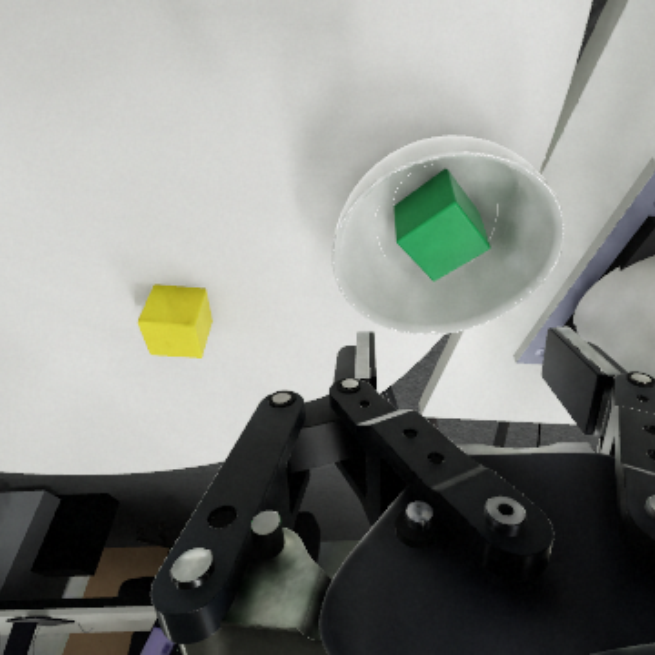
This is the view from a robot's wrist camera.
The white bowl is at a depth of 315 mm.
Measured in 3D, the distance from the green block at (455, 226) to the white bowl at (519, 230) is 62 mm.
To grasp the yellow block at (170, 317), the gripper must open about 65 mm.
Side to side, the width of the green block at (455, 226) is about 63 mm.
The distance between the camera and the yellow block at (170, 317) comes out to 374 mm.
